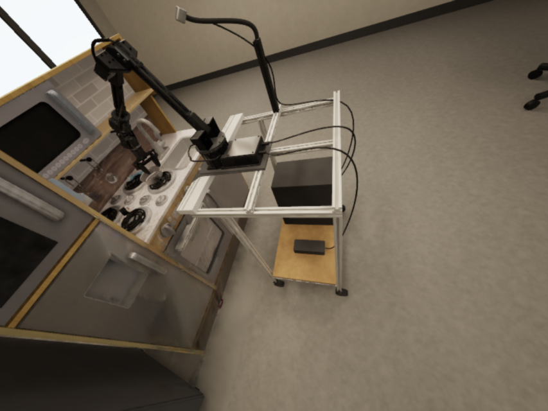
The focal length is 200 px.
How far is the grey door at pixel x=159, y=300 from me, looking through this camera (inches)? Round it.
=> The depth is 28 in.
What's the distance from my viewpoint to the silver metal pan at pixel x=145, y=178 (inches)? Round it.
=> The camera is 33 in from the silver metal pan at pixel x=145, y=178.
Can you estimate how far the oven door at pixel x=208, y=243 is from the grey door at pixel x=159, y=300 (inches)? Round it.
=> 14 in or so.
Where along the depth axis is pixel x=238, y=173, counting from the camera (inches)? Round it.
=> That's 50 in.
